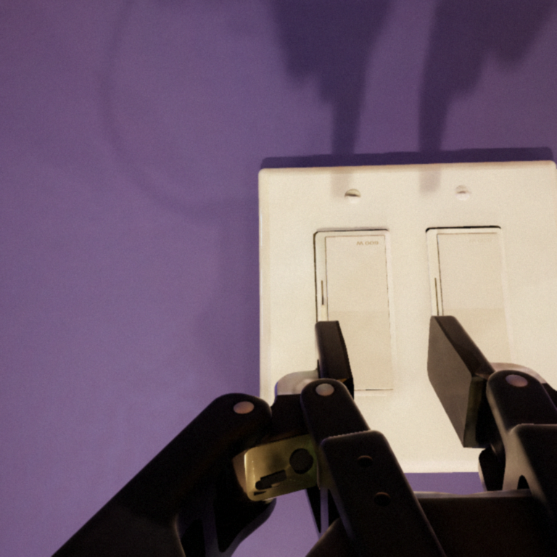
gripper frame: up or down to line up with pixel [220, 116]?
Up.
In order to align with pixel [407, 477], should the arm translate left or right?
Right.
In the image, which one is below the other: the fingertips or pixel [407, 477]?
Pixel [407, 477].
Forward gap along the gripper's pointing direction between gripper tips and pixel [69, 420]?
About 3.1 centimeters.
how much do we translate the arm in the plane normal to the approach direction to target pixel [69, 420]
11.7 centimeters left and 4.8 centimeters down.
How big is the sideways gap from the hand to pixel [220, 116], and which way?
5.9 centimeters left.
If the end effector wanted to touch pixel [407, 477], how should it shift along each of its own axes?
1.8 centimeters right, 6.6 centimeters down and 1.9 centimeters forward.
